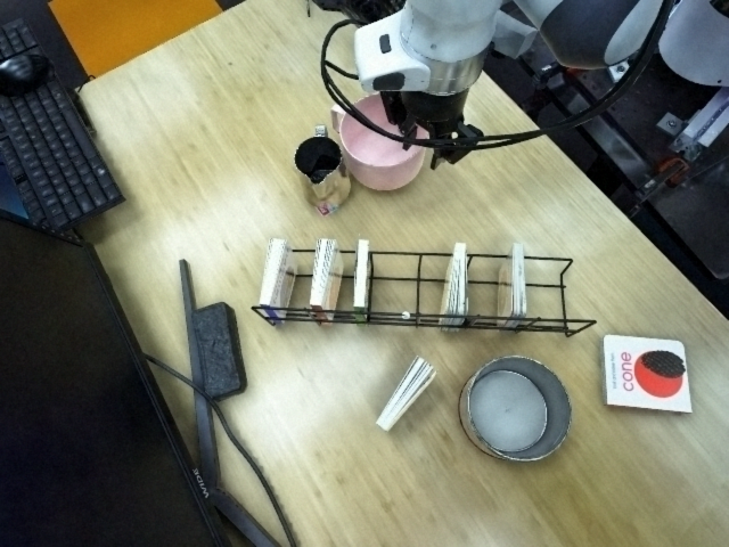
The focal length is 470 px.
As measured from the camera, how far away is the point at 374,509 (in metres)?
0.568

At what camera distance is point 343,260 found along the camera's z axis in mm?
683

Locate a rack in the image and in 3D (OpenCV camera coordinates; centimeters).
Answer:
[313, 319], at (-6.5, 5.9, 60.0)

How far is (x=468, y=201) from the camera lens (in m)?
0.704

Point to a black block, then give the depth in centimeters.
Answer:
(229, 367), 60.9 centimeters

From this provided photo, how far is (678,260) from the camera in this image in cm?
142.6

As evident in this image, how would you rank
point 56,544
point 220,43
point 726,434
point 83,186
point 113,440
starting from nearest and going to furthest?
point 56,544
point 113,440
point 726,434
point 83,186
point 220,43

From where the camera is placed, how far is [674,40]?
710 mm

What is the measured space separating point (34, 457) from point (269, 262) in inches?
11.76

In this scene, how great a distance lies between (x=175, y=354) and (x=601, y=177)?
989 mm

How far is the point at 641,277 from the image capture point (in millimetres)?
647

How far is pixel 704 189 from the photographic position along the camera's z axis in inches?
29.22

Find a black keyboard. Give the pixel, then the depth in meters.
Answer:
(40, 131), 0.710 meters

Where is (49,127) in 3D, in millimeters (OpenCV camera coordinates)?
(-481, -224, 711)

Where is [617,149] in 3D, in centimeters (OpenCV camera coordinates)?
(42.2, -20.6, 77.6)

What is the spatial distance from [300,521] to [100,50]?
2.025 m

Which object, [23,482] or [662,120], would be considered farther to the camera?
[662,120]

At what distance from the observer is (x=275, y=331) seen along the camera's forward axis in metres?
0.653

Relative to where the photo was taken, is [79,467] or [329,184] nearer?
[79,467]

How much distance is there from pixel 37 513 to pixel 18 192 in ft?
1.667

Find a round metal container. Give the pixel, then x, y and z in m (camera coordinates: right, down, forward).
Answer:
[527, 417], at (0.200, 0.176, 0.569)
